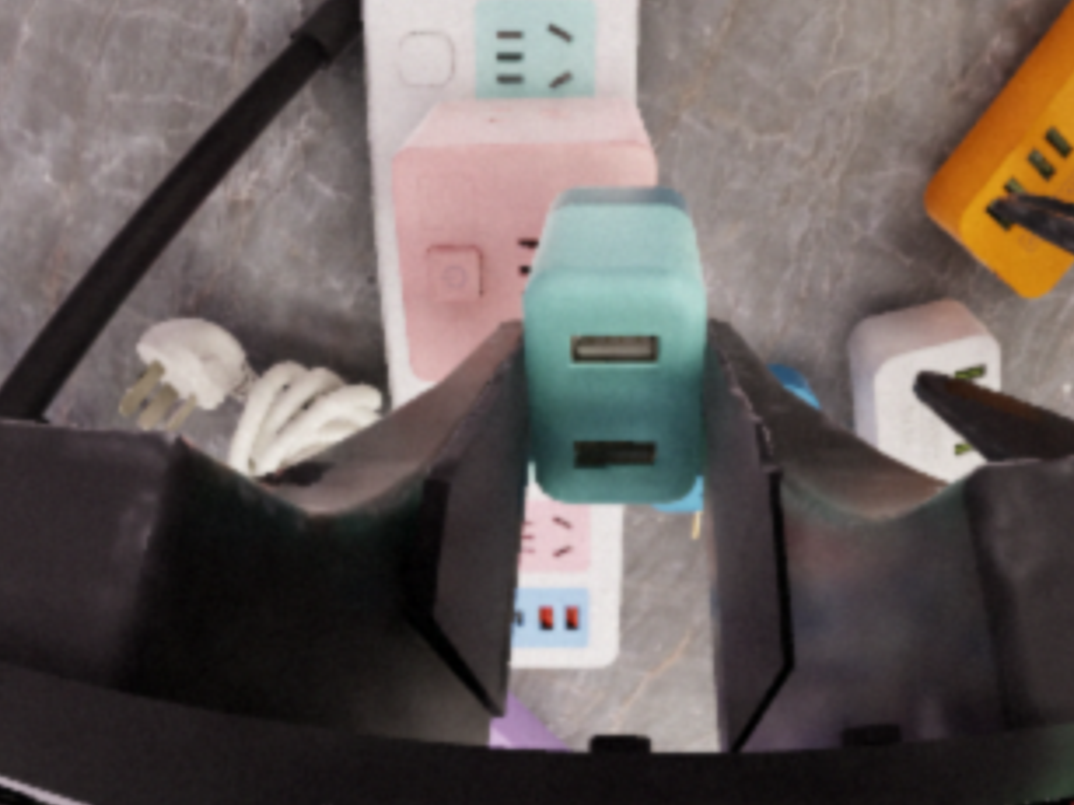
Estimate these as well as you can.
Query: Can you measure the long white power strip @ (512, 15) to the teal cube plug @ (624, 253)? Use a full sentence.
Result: The 3D distance between the long white power strip @ (512, 15) and the teal cube plug @ (624, 253) comes to 5.1 inches.
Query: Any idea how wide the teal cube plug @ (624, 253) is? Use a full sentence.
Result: A gripper closing on the teal cube plug @ (624, 253) needs an opening of about 1.0 inches.
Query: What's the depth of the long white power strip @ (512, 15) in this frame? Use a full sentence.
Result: In camera coordinates, the long white power strip @ (512, 15) has a depth of 9.0 inches.
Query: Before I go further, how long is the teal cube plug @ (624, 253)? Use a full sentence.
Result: Along its longest axis, the teal cube plug @ (624, 253) measures 2.2 inches.
